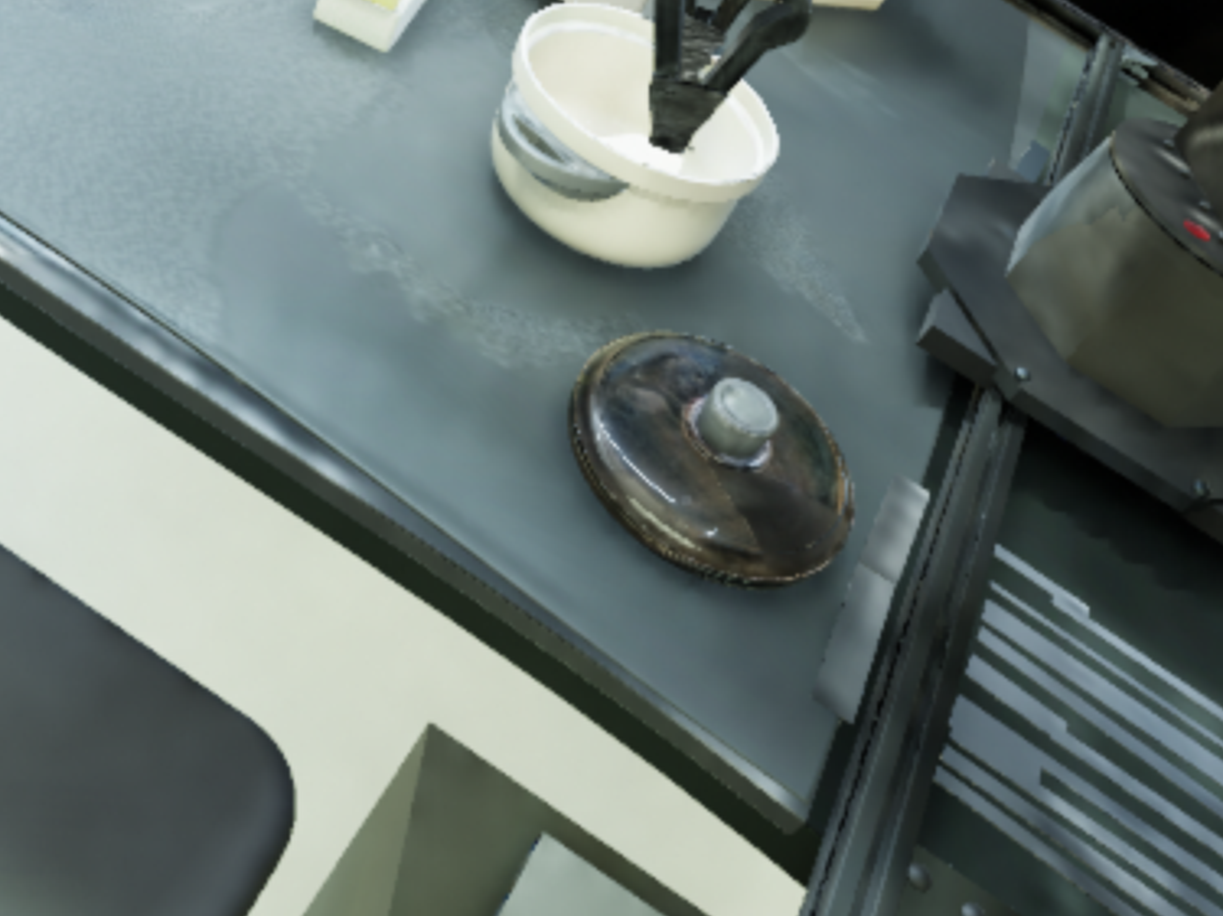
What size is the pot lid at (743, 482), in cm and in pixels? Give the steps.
Physical size ≈ 11.1 cm
Opposite edges: (580, 373), (841, 547)
Size in pixels = sqrt((841 - 580)^2 + (547 - 373)^2) = 314 px
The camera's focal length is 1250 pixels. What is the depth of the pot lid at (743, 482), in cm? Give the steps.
Distance from the camera = focal length * physical size / size in pixels = 1250 * 11.1 / 314 = 44.2 cm
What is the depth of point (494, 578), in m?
0.388
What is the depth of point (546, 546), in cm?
40.4
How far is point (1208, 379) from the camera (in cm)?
52.9
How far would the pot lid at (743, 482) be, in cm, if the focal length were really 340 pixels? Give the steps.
Distance from the camera = focal length * physical size / size in pixels = 340 * 11.1 / 314 = 12.0 cm
